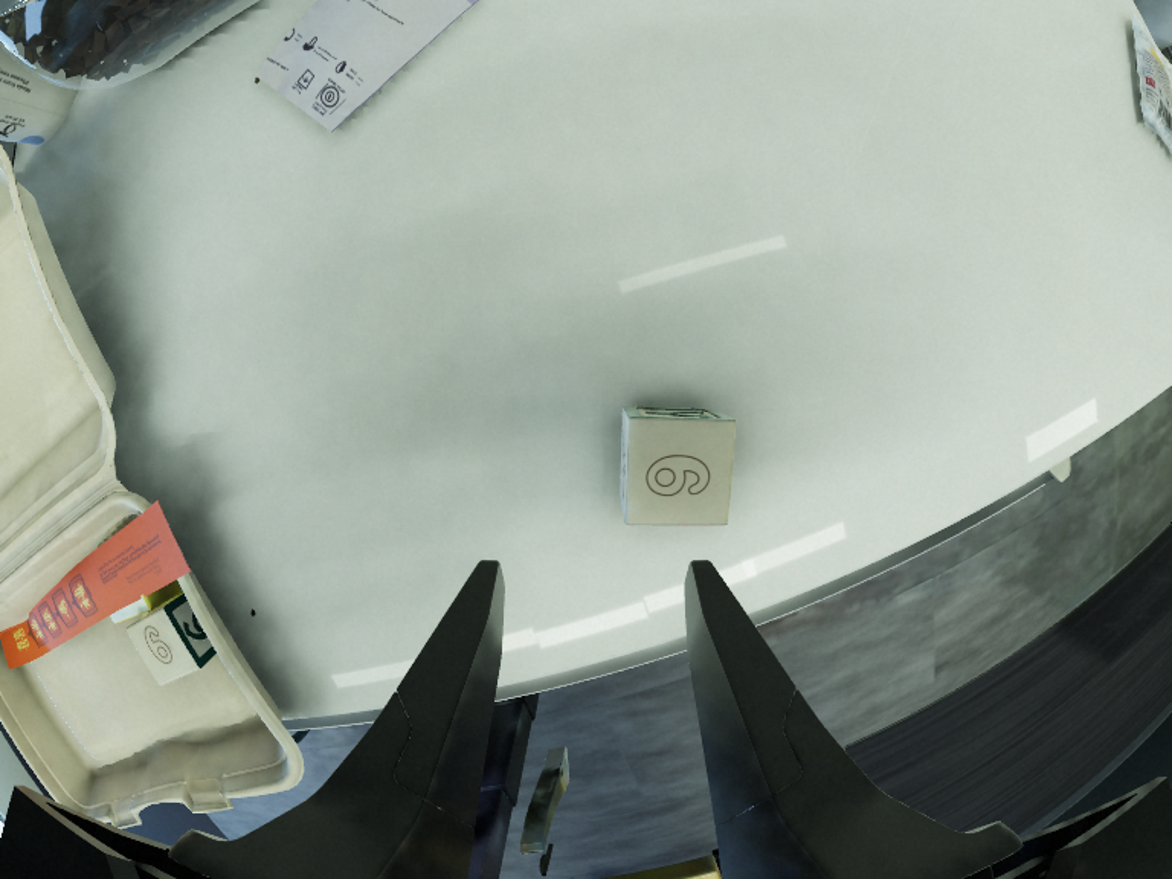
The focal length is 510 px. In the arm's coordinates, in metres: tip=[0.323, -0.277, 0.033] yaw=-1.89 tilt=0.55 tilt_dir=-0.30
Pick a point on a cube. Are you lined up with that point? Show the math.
Cube: pixel (684, 461)
Where the gripper would land: (593, 491)
Error right in the picture ≈ 0.025 m
Error up in the picture ≈ 0.017 m
Picture right, in the arm's axes = (cos(yaw), sin(yaw)) = (cos(-1.89), sin(-1.89)) = (-0.314, -0.949)
Picture up, in the arm's axes = (-sin(yaw), cos(yaw)) = (0.949, -0.314)
Move = error right × picture right + error up × picture up = 0.025 × (-0.314, -0.949) + 0.017 × (0.949, -0.314) = (0.008, -0.029) m
Target = tip + move = (0.323, -0.277) + (0.008, -0.029) = (0.331, -0.306) m
Distance to move = √(0.008² + (-0.029)²) = 0.030 m
Lined up (within 0.02 m)? 0.030 ≥ 0.02, so no
